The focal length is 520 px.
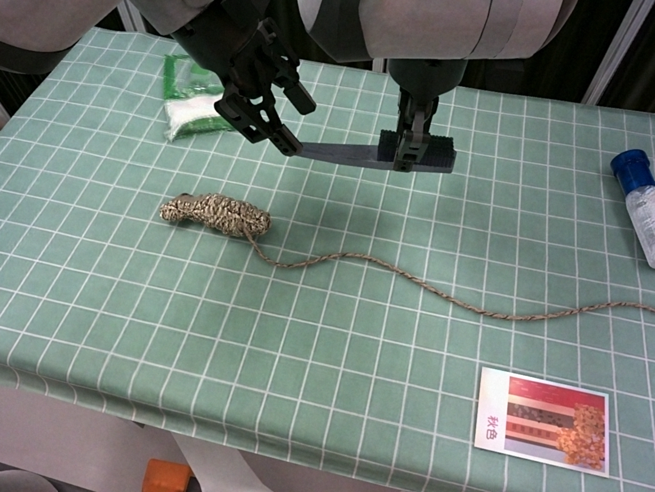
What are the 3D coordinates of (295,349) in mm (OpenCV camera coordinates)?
(-39, 126, 627)

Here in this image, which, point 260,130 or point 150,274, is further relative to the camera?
point 150,274

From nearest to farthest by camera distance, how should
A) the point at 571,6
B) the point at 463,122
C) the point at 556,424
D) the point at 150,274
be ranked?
the point at 571,6
the point at 556,424
the point at 150,274
the point at 463,122

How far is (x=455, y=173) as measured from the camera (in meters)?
0.766

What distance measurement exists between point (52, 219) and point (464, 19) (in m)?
0.636

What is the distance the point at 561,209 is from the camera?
73.0 cm

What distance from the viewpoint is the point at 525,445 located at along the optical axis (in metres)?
0.562

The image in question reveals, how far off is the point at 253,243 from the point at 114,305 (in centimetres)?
19.1

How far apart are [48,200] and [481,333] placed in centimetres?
62.8

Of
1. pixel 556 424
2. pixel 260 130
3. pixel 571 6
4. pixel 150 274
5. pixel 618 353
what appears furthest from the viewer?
pixel 150 274

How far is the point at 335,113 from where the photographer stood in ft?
2.735

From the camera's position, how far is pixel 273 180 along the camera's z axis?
763 mm

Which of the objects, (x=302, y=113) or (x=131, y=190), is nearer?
(x=302, y=113)

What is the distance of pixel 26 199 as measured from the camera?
2.457 ft

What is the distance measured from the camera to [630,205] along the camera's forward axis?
70.2 centimetres

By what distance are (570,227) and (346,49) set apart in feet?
1.681

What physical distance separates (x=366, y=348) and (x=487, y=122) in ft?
1.394

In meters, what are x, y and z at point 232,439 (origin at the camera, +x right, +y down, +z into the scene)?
(-0.113, 0.229, 0.613)

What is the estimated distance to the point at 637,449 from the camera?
0.562 meters

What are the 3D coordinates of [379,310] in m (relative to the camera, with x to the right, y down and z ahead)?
(0.065, 0.082, 0.652)

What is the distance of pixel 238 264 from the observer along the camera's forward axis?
0.689 meters

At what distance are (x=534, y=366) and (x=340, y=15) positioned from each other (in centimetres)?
48.0

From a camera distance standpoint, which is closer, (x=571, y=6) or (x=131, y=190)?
(x=571, y=6)
